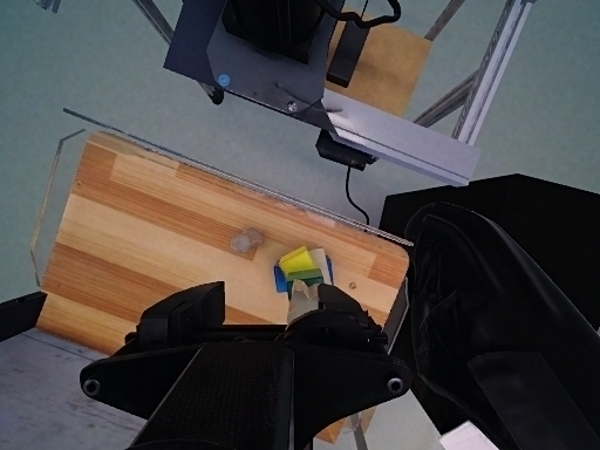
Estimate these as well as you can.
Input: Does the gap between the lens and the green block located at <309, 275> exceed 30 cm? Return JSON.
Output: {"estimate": false}
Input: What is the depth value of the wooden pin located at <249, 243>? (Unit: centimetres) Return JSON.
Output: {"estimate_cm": 23.2}
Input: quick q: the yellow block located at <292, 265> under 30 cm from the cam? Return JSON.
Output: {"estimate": true}
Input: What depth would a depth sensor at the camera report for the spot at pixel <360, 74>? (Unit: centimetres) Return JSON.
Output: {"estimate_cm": 63.2}
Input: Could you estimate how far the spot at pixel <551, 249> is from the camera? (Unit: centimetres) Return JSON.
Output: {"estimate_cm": 34.0}
